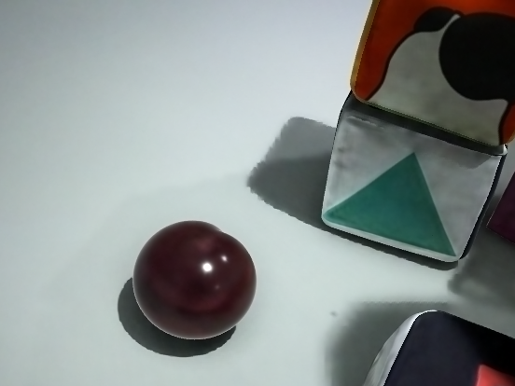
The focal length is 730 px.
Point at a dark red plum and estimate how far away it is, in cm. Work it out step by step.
Position in the image: (171, 267)
Opposite edges: (141, 248), (246, 313)
Size in pixels = sqrt((246 - 141)^2 + (313 - 248)^2) = 123 px
True size ≈ 5.3 cm
Depth = focal length * true size / size in pixels = 730 * 5.3 / 123 = 31.5 cm
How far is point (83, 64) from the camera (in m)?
0.468
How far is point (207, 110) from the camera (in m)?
0.452
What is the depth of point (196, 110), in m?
0.450
